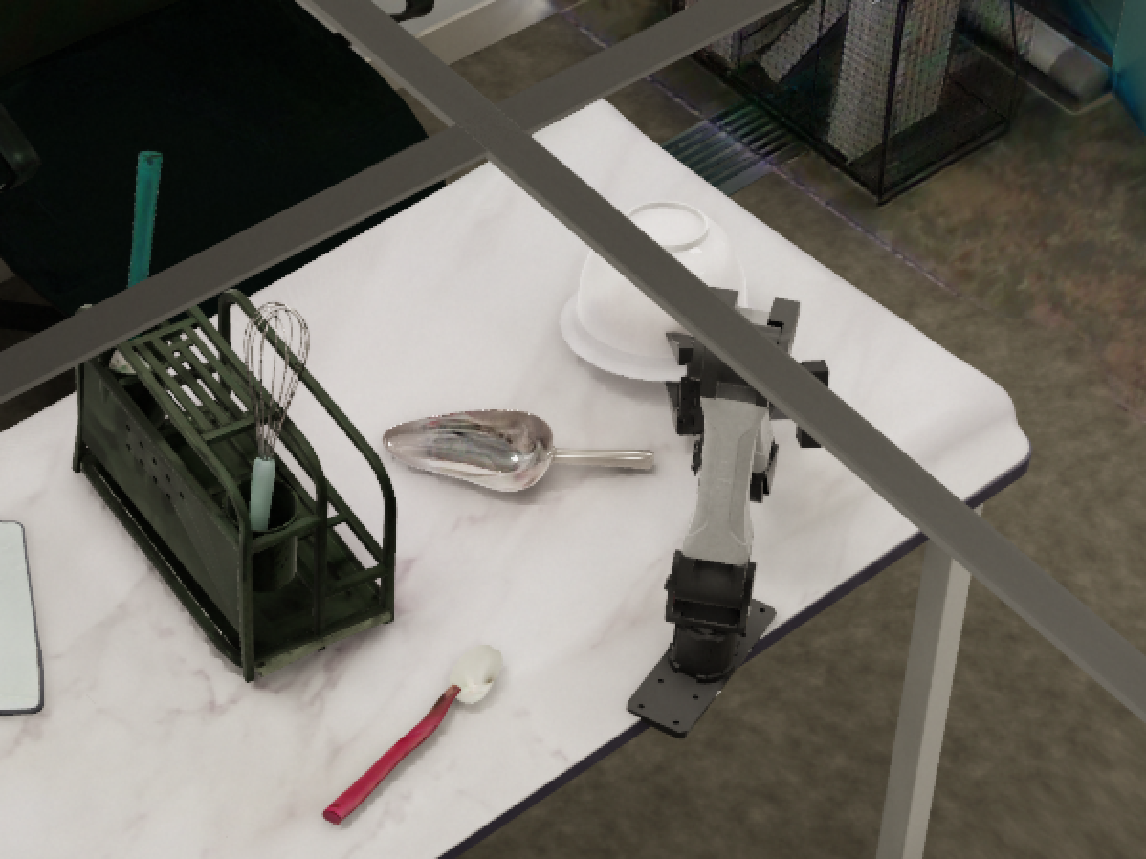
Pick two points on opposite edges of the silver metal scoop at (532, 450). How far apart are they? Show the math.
True size: about 27.5 cm
Opposite edges: (386, 450), (650, 450)
Apparent size = 650 - 386 = 264 px
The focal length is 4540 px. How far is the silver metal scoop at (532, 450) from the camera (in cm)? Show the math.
Depth = focal length * true size / apparent size = 4540 * 27.5 / 264 = 472.9 cm
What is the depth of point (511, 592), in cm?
462.4
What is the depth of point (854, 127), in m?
6.106
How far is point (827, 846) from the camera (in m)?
5.345
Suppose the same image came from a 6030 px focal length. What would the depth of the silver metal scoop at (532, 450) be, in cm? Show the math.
Depth = focal length * true size / apparent size = 6030 * 27.5 / 264 = 628.1 cm
